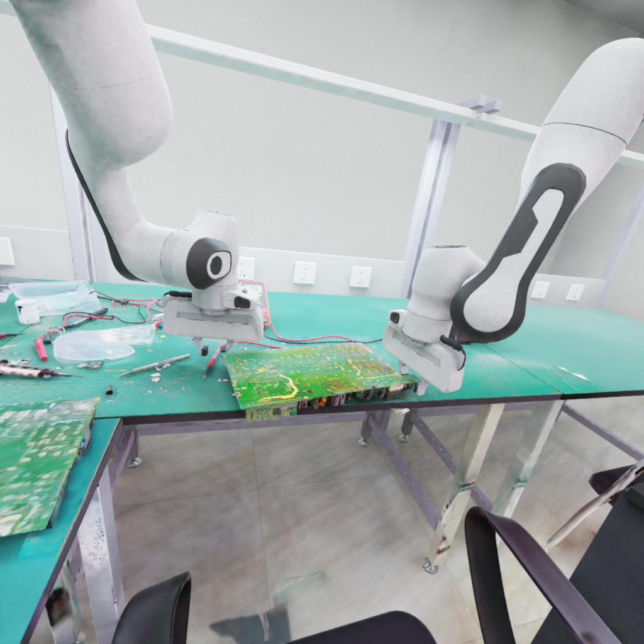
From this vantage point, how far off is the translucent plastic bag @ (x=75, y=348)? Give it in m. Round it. Roughly 0.64 metres.
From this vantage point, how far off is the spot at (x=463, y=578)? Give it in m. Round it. Roughly 1.07 metres.
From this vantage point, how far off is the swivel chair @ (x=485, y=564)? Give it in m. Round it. Roughly 0.58 metres.
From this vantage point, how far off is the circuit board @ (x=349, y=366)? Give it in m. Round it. Roughly 0.68 metres.
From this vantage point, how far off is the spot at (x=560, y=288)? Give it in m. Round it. Roughly 1.67 metres.
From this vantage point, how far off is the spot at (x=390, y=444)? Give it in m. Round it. Roughly 1.36 metres.
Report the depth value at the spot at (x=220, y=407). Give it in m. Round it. Roughly 0.56 metres.
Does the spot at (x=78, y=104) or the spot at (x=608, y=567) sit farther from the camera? The spot at (x=608, y=567) is the farther one.
